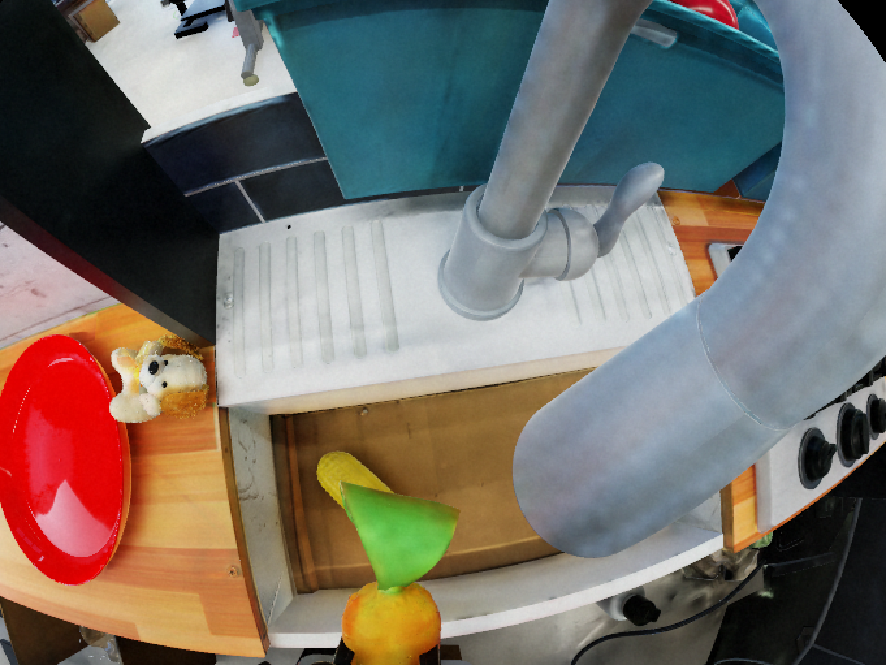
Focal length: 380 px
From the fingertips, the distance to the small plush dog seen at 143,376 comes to 18 centimeters.
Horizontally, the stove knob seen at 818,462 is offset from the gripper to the right.
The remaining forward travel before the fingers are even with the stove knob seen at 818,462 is 3 centimeters.
